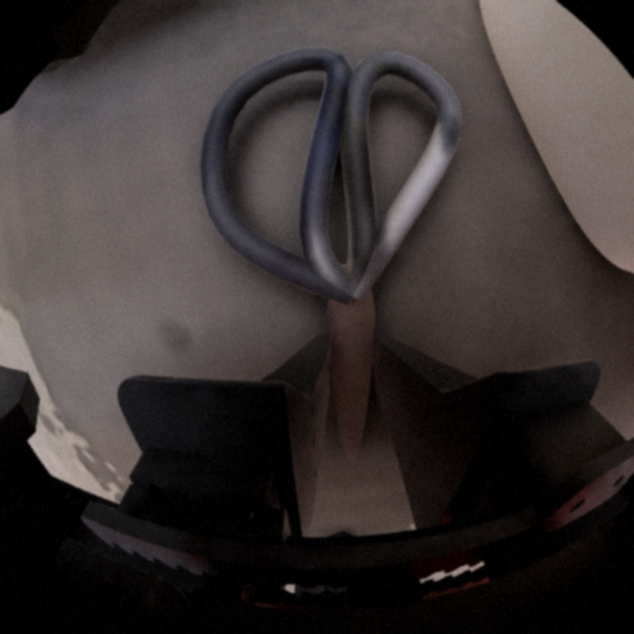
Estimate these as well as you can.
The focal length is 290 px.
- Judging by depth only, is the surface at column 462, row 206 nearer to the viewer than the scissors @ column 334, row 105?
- No
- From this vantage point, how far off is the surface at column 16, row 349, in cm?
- Approximately 12.9 cm
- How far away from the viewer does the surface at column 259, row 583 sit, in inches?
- Approximately 1.5 in
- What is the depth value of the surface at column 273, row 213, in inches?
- Approximately 4.2 in
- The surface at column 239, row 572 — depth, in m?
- Approximately 0.024 m
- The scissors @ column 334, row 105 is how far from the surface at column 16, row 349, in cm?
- Approximately 25.9 cm
